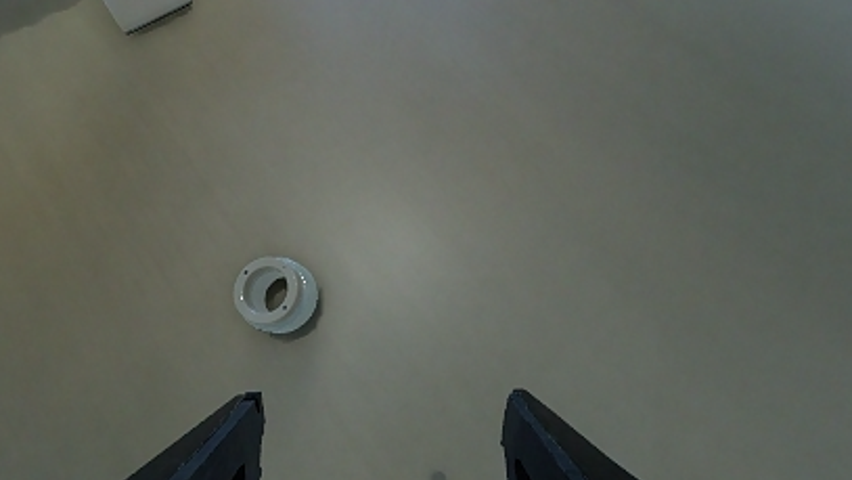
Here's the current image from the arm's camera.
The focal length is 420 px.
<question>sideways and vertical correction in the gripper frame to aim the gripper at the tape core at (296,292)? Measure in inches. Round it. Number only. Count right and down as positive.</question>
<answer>[-2, 2]</answer>
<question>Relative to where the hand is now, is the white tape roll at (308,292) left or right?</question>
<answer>left</answer>
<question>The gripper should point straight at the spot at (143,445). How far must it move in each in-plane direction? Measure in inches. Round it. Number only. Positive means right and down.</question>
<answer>[-6, 6]</answer>
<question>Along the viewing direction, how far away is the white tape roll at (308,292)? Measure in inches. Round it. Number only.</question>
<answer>10</answer>
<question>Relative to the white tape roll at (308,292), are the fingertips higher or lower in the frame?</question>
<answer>lower</answer>
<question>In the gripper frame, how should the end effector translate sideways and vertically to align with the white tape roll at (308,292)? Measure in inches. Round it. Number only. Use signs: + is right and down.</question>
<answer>[-2, 2]</answer>
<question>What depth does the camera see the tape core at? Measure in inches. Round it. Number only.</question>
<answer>9</answer>
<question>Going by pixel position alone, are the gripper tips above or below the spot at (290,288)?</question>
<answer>below</answer>
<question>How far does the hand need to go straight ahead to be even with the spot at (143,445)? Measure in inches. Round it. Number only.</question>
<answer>4</answer>
